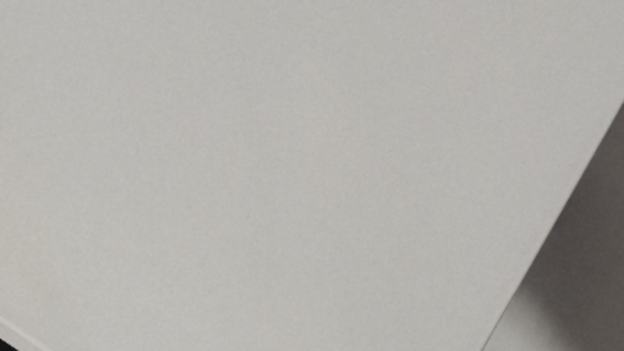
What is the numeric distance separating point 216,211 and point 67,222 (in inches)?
0.88

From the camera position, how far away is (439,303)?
0.50 meters

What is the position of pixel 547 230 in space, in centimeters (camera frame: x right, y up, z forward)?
(3.5, -0.8, 50.6)

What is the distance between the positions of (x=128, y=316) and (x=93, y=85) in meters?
0.03

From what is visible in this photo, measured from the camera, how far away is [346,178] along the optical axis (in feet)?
1.63

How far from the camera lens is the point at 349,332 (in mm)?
493

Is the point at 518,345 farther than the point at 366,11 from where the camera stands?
Yes

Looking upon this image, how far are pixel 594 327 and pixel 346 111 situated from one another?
122 mm

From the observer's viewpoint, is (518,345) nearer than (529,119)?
No

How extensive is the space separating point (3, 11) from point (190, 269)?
0.148 ft

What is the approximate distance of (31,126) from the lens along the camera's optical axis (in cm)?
48.0

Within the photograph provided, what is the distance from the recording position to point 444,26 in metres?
0.51

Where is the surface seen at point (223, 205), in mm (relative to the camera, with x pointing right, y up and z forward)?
(-13, -4, 489)

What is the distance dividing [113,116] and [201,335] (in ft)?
0.11

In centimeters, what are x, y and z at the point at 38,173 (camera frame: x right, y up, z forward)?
(-3.8, 0.0, 48.0)

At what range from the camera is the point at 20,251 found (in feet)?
1.56

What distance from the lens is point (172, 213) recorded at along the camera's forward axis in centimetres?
48.6

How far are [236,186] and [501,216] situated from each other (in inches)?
1.64

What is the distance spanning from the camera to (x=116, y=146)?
484 mm

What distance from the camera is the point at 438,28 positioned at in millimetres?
505
